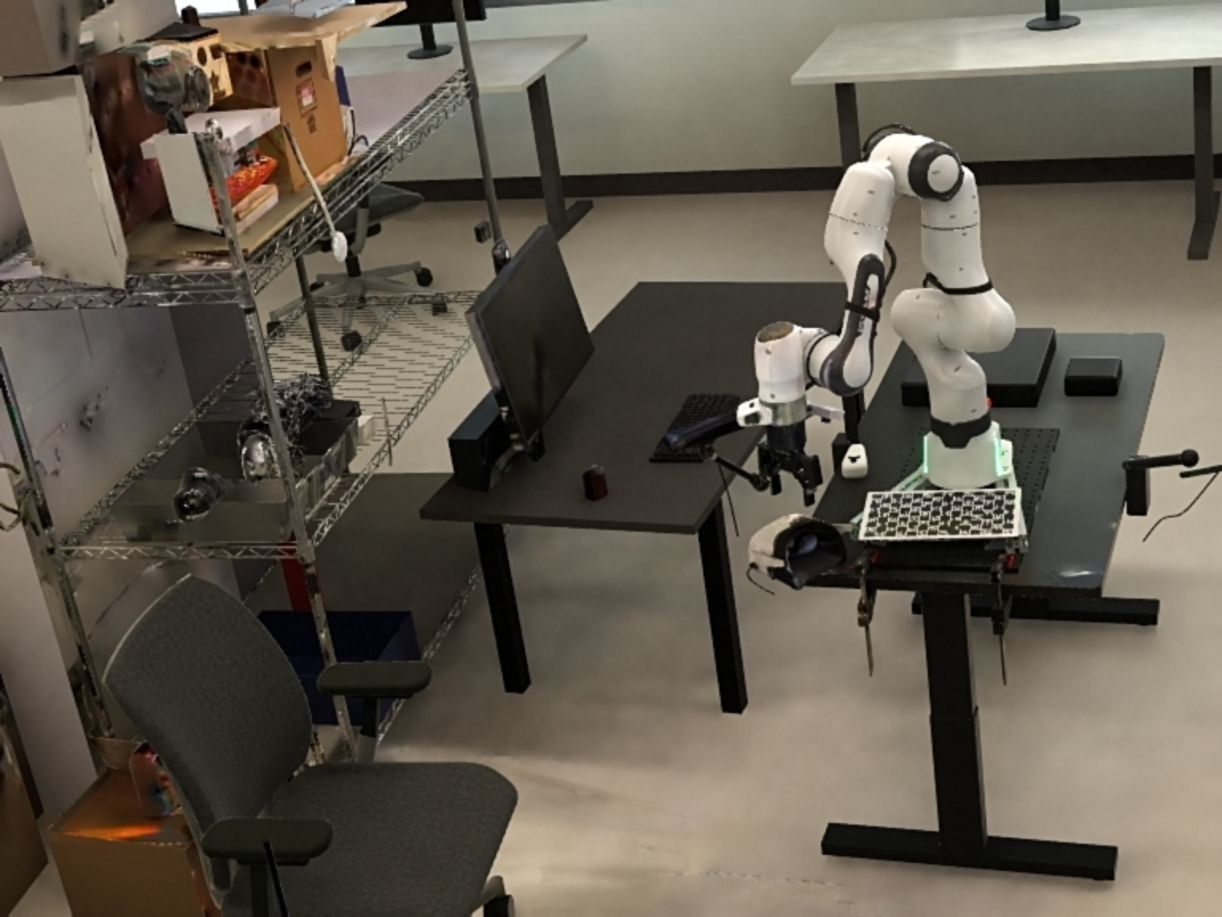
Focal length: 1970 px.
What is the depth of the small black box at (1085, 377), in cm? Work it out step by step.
Actual size: about 12.1 cm
Edge pixels: (1064, 377), (1121, 377)
Apparent size = 1121 - 1064 = 57 px
Distance = focal length * actual size / apparent size = 1970 * 12.1 / 57 = 418.2 cm
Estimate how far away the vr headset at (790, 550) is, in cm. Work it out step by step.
Actual size: about 19.8 cm
Edge pixels: (749, 542), (846, 561)
Apparent size = sqrt((846 - 749)^2 + (561 - 542)^2) = 99 px
Distance = focal length * actual size / apparent size = 1970 * 19.8 / 99 = 394.0 cm
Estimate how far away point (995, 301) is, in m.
3.73
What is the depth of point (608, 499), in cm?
448.9
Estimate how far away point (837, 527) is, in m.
3.83
